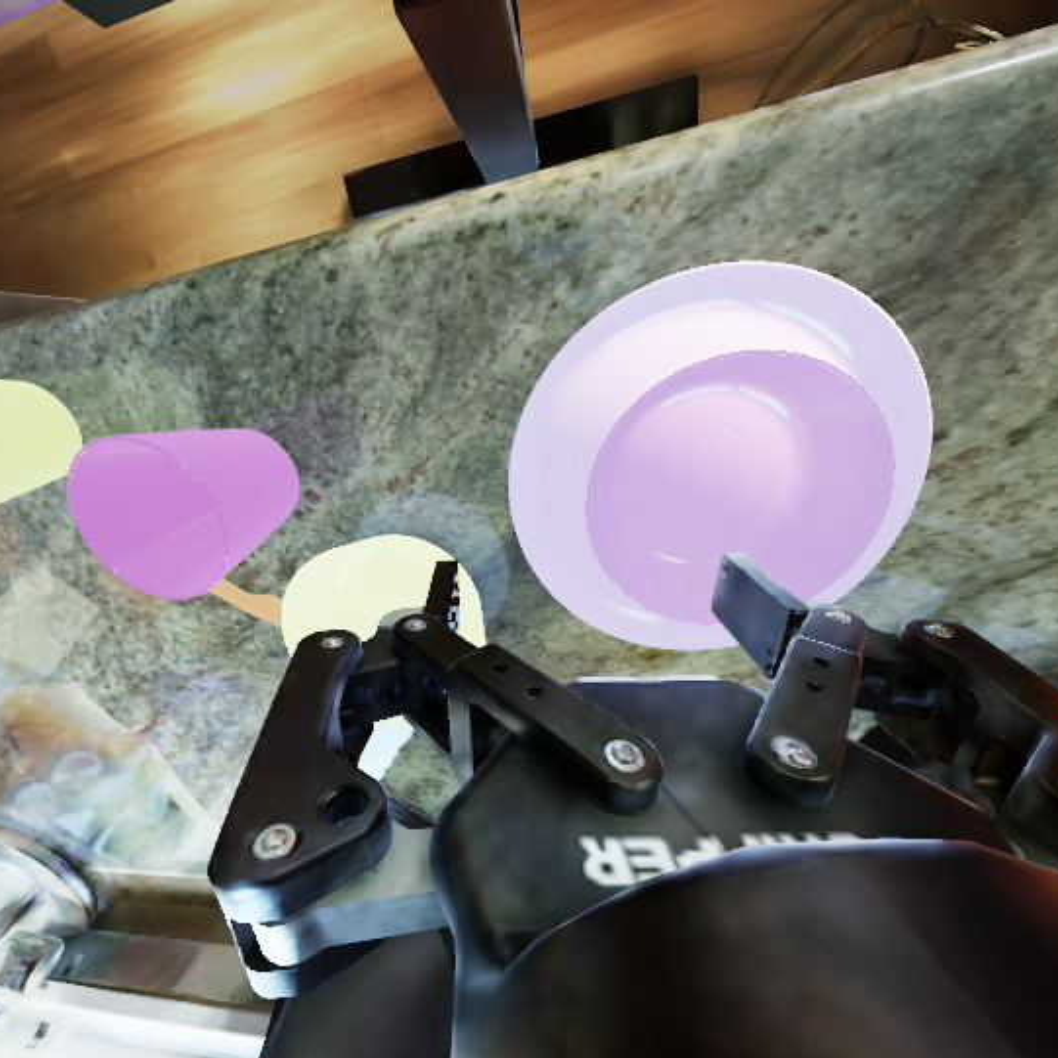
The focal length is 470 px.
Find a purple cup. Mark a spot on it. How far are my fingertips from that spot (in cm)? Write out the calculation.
Where the fingertips would meet: at (582, 568), depth ~ 17.0 cm
Purple cup: at (165, 511), depth ~ 25.7 cm
Forward = object depth - fingertip depth = 25.7 - 17.0 = 8.7 cm
Right of the fingertips ~ -20.9 cm
Down from the fingertips ~ -3.0 cm
Total distance = sqrt(forward**2 + right**2 + down**2) = sqrt(8.7**2 + (-20.9)**2 + (-3.0)**2) = 22.8 cm
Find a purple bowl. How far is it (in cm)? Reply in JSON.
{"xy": [814, 454], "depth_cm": 22.1}
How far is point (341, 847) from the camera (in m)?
0.063
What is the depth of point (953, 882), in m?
0.035
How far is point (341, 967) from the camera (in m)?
0.071
